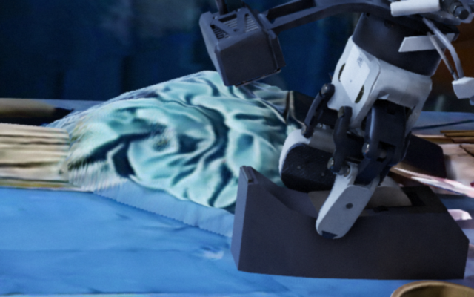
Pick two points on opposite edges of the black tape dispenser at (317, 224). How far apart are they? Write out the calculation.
Actual size ≈ 15.6 cm
Edge pixels: (234, 218), (465, 235)
Apparent size = √((465 − 234)² + (235 − 218)²) = 232 px
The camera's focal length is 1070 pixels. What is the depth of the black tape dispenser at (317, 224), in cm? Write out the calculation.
Distance from the camera = focal length × actual size ÷ apparent size = 1070 × 15.6 ÷ 232 = 71.9 cm
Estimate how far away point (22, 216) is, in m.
0.828
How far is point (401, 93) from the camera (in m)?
0.645
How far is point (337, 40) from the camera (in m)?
1.496
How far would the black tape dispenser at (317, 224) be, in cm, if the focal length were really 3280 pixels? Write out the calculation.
Distance from the camera = focal length × actual size ÷ apparent size = 3280 × 15.6 ÷ 232 = 220.6 cm
